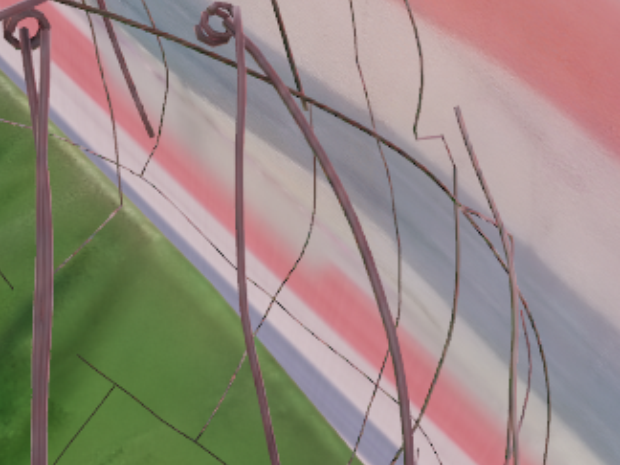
Looking through the camera, the surface at (37, 420) is about 134 millimeters away.
Seen from the camera, the surface at (2, 381) lies at a depth of 404 millimeters.
By my estimate, the surface at (140, 433) is 406 millimeters from the camera.
